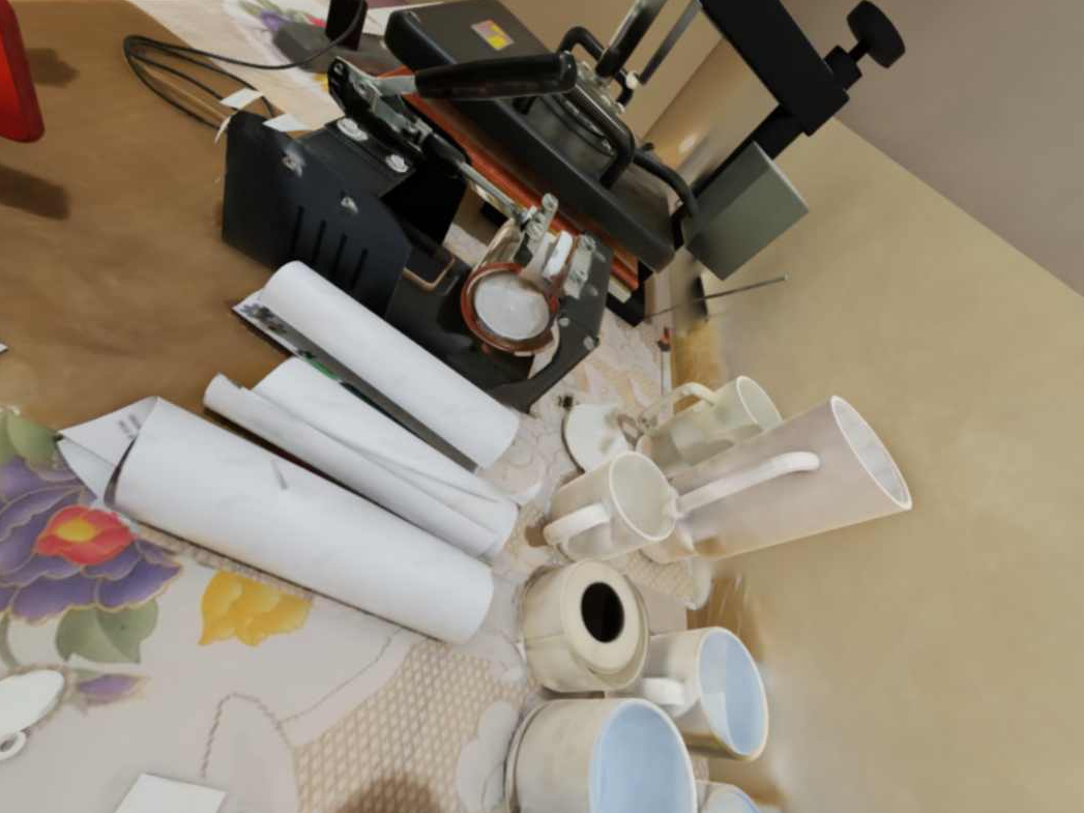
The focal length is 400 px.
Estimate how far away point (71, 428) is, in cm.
22.8
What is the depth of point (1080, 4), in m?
0.46
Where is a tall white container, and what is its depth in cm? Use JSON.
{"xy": [726, 516], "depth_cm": 36.1}
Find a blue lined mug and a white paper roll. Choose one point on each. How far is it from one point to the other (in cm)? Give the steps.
Blue lined mug: at (574, 796), depth ≈ 21.6 cm
White paper roll: at (296, 511), depth ≈ 23.1 cm
Offset in the image plane ≈ 21.9 cm
Depth offset = 23.1 − 21.6 = 1.5 cm
Total distance = √(offset in the image plane² + depth offset²) = √(21.9² + 1.5²) = 22.0 cm
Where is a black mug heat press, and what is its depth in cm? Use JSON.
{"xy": [280, 199], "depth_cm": 30.5}
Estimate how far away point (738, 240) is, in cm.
54.8
